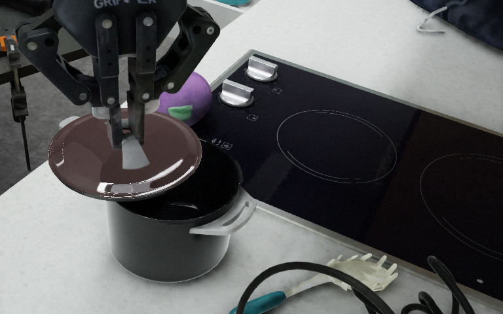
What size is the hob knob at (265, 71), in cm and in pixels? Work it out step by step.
Real span ≈ 4.1 cm
Edge pixels: (248, 65), (276, 76)
Apparent span = √((276 − 248)² + (76 − 65)²) = 30 px
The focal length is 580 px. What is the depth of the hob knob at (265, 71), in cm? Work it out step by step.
Distance = focal length × real span ÷ apparent span = 580 × 4.1 ÷ 30 = 79.3 cm
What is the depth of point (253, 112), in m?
0.70
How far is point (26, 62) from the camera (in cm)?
98.4
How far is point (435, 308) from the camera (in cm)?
43.0
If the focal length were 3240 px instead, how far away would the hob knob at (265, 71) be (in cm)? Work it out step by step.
Distance = focal length × real span ÷ apparent span = 3240 × 4.1 ÷ 30 = 442.8 cm
